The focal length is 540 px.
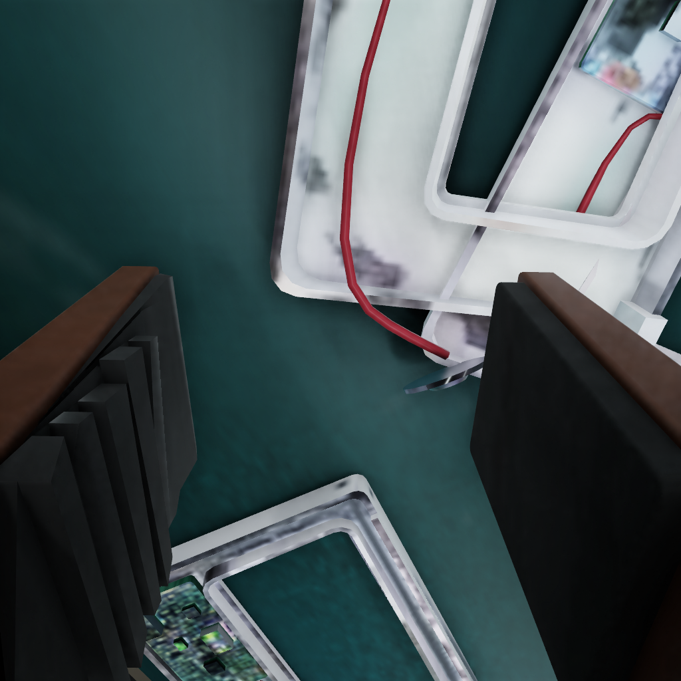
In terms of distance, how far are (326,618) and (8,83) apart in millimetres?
125

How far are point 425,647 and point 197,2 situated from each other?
14.1cm

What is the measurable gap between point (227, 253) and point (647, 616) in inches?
2.95

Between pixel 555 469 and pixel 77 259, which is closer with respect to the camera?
pixel 555 469

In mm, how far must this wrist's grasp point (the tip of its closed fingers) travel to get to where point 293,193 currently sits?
29

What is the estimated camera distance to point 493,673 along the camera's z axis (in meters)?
0.143

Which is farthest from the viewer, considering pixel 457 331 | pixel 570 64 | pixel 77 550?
pixel 457 331

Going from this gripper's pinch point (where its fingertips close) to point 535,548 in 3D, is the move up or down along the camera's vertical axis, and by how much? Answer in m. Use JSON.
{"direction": "down", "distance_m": 0.016}

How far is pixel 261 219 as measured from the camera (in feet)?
0.290

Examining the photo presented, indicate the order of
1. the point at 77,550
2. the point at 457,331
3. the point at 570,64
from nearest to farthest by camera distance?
the point at 77,550
the point at 570,64
the point at 457,331

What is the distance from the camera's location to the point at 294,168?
7.8cm

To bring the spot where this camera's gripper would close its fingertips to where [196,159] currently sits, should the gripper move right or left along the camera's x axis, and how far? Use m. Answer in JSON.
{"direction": "left", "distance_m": 0.022}

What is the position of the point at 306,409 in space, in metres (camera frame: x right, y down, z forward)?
(-0.007, 0.013, 0.104)

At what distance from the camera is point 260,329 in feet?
0.317

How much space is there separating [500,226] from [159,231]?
0.054 meters

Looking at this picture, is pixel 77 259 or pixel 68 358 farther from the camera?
pixel 77 259

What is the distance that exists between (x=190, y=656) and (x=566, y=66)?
140mm

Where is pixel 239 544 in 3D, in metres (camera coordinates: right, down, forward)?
(-0.022, 0.044, 0.115)

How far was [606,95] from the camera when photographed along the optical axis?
8.2 cm

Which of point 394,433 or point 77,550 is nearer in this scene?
point 77,550

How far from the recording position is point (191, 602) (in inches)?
4.64

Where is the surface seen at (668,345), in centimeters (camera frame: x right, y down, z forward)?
(6.4, 0.1, 10.5)

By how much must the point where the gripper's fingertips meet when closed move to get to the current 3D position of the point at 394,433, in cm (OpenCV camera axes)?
(1.1, 1.5, 3.9)

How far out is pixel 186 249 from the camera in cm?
9.0

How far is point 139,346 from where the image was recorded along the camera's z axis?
0.049 m

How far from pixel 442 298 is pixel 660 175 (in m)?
0.037

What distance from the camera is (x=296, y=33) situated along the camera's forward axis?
0.255 ft
